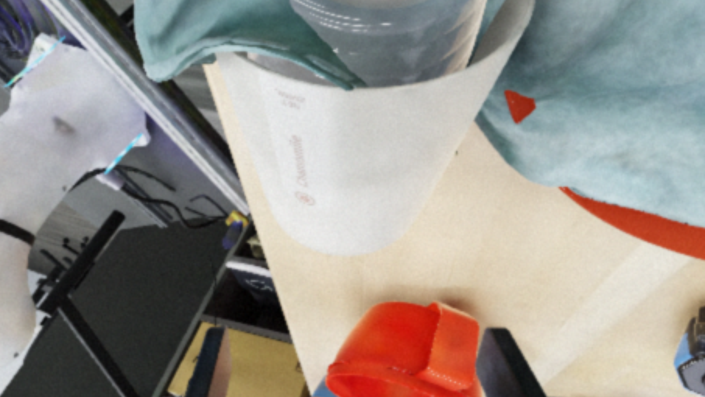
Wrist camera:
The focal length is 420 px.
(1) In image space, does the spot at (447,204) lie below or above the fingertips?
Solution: The spot at (447,204) appears above the fingertips in the image.
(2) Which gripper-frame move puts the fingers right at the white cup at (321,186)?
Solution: My fingers reach the white cup at (321,186) once I move 11 mm to the left, 46 mm up and 16 mm forward.
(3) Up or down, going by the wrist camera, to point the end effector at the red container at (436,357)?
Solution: In the camera picture, the jaws need to travel toward the red container at (436,357) by going down.
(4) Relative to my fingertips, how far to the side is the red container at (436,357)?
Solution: Compared with the fingertips, the red container at (436,357) sits off to the side by 75 mm to the right.
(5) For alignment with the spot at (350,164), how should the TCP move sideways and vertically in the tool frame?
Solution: The alignment correction needed for the spot at (350,164) in the gripper frame is 3 mm to the left and 58 mm up.
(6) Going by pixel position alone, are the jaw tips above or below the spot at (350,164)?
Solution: The jaw tips appear below the spot at (350,164) in the picture.
